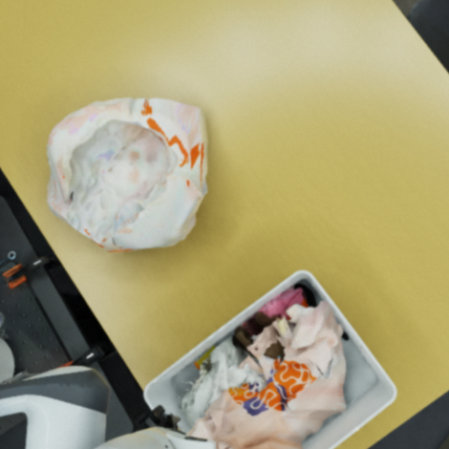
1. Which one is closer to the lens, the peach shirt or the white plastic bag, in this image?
peach shirt
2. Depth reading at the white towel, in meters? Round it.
1.2
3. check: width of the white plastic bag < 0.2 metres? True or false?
false
